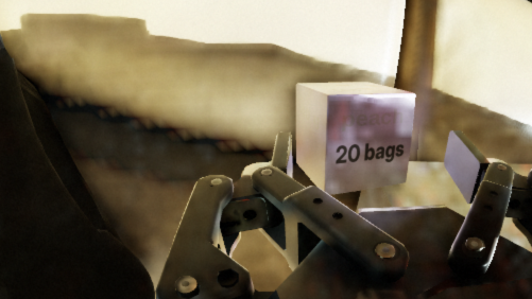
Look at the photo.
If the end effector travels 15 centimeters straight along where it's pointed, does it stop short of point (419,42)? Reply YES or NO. NO
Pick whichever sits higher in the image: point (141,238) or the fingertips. the fingertips
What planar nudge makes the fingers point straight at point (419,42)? 5.5 centimeters right and 4.1 centimeters up
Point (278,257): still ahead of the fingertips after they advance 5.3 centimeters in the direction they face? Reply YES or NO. NO
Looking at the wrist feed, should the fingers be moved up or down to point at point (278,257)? down
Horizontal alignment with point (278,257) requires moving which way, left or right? left
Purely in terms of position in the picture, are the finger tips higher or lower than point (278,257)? higher
